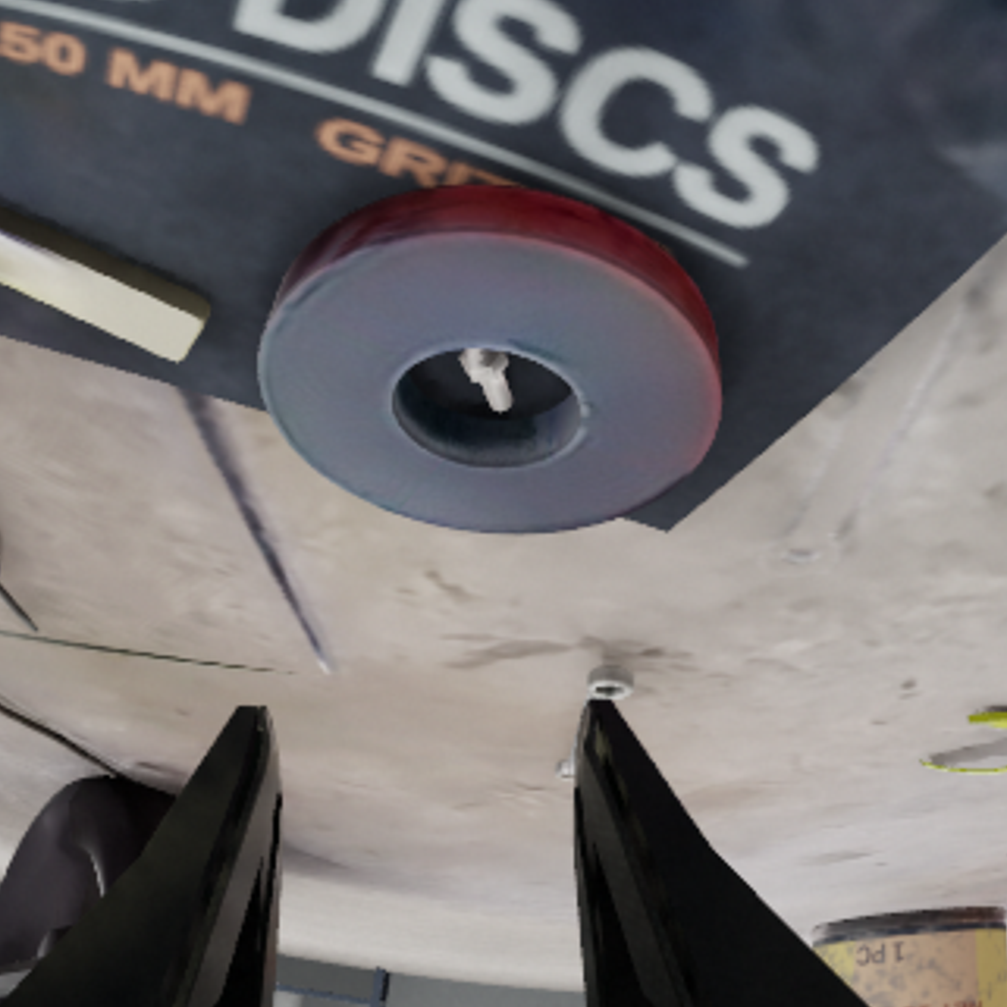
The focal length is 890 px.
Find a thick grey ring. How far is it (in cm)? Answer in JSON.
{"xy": [512, 261], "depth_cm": 14.7}
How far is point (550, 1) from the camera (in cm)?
11.9
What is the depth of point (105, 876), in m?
0.54
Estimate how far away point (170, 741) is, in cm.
52.9
